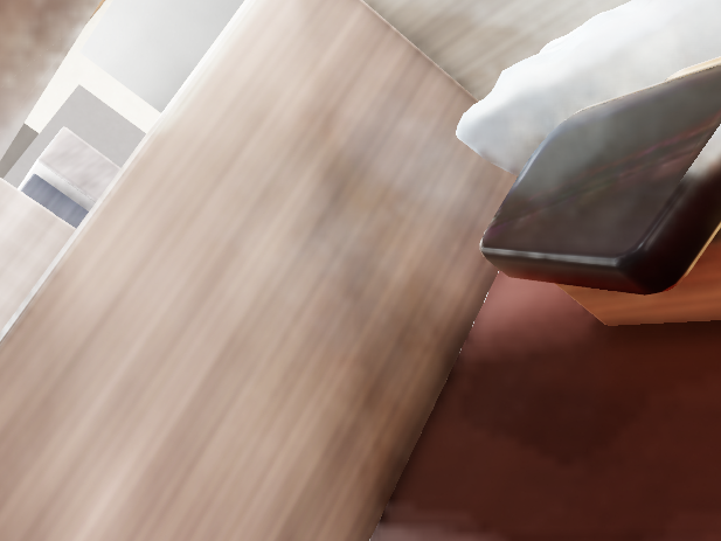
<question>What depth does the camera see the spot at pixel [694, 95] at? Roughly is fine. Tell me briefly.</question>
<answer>Maybe 18 centimetres.</answer>
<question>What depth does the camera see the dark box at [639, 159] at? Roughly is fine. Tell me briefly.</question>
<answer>Maybe 18 centimetres.</answer>
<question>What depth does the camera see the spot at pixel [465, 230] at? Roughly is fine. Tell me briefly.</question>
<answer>Maybe 30 centimetres.</answer>
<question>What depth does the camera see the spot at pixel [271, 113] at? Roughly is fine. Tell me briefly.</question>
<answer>Maybe 28 centimetres.</answer>
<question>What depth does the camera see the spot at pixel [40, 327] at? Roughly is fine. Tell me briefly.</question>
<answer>Maybe 24 centimetres.</answer>
